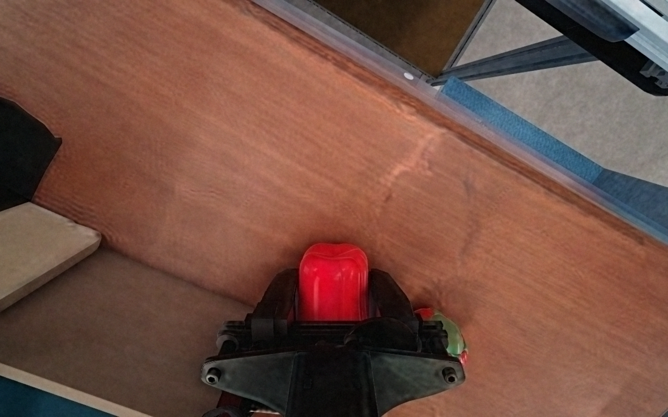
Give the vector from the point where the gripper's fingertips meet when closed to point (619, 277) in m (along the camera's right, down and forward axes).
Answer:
(0.173, -0.002, 0.012)

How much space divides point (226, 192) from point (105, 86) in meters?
0.079

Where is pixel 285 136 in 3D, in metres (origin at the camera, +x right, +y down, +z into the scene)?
(-0.026, -0.038, 0.181)

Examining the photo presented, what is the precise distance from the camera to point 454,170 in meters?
0.186

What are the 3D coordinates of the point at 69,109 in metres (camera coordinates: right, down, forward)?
(-0.137, -0.051, 0.177)

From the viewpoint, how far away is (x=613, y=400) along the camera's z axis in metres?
0.234

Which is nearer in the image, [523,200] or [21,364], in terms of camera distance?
[21,364]

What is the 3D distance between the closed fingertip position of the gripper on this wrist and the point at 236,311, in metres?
0.060

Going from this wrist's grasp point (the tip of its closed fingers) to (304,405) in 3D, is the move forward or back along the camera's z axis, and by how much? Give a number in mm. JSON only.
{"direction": "back", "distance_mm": 88}

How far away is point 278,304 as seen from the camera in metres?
0.154

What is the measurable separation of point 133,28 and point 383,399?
0.203m

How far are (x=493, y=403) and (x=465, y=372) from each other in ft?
0.111

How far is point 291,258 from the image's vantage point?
0.202m

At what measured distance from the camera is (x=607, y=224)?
196 mm

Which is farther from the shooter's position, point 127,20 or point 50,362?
point 127,20

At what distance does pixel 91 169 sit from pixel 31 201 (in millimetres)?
42

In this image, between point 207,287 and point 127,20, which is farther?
point 207,287

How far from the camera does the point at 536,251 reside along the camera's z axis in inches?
7.90

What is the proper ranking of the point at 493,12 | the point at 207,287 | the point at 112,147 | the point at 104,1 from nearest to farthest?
1. the point at 104,1
2. the point at 112,147
3. the point at 207,287
4. the point at 493,12

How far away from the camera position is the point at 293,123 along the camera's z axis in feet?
0.587

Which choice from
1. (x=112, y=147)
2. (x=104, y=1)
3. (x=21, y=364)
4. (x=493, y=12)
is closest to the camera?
(x=21, y=364)

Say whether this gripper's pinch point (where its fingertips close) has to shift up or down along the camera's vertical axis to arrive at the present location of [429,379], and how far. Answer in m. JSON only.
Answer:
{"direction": "down", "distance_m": 0.022}

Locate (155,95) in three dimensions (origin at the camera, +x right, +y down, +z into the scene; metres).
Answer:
(-0.091, -0.058, 0.175)

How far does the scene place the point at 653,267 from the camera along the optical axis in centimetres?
20.4

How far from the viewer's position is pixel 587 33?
0.644 feet

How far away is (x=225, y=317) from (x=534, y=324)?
19.0 cm

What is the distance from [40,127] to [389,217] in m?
0.192
